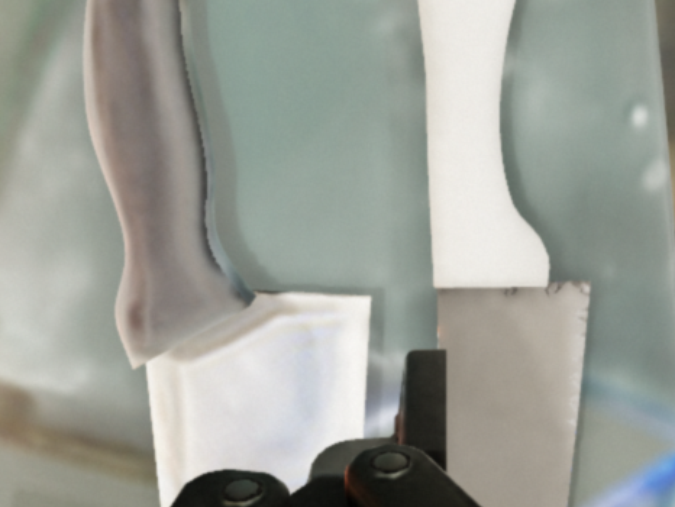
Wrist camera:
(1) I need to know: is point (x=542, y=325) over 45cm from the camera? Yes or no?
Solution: No.
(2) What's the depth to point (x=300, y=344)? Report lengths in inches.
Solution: Approximately 12.3in.
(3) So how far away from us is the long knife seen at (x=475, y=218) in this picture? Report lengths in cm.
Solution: Approximately 28.3cm.
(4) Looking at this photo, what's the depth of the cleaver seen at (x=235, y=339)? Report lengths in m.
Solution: Approximately 0.315m.
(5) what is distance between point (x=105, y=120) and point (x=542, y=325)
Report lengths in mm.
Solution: Approximately 151mm.
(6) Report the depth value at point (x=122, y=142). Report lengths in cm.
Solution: Approximately 28.4cm.
